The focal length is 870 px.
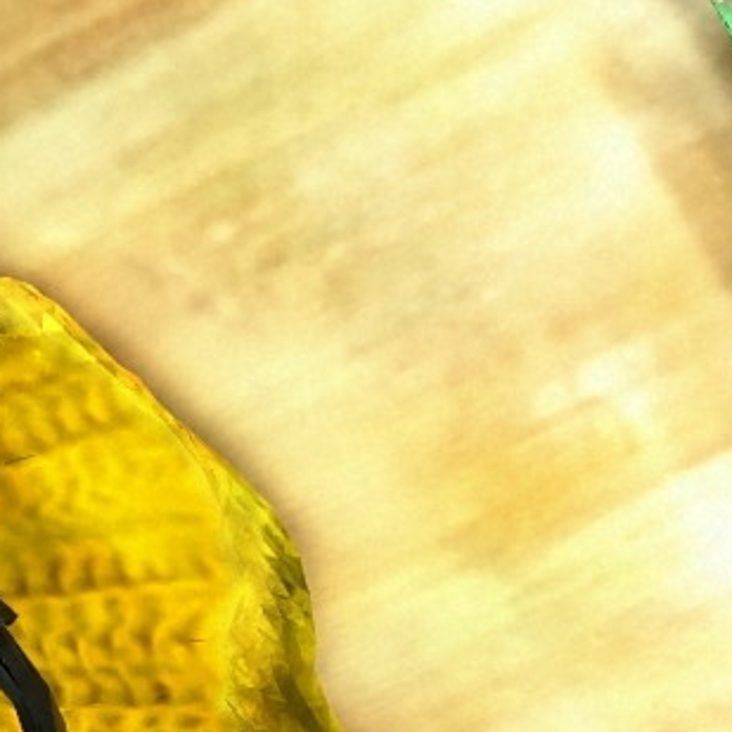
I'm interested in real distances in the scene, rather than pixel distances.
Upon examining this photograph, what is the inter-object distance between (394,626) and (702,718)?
6.5 cm

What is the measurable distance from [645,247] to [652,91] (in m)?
0.03

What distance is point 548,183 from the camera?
154mm

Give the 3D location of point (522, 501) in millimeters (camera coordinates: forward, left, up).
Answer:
(161, -29, -25)

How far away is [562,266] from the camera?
0.16 m

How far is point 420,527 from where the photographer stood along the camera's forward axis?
16.2 cm

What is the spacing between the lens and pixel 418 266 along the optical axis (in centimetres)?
15.6

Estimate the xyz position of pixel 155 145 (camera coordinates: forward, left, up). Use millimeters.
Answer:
(154, 35, 36)

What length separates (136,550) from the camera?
0.515ft

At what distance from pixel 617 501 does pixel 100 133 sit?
0.11 metres

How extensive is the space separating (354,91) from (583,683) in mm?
117

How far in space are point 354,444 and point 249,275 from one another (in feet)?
0.11

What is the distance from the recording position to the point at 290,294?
157 millimetres

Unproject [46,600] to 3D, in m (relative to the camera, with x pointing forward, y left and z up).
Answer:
(0.159, 0.059, -0.044)

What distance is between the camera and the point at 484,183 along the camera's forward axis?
0.15 metres

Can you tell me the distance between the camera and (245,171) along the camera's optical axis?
0.15 meters

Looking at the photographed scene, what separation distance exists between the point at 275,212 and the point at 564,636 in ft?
0.31

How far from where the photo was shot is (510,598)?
0.535ft
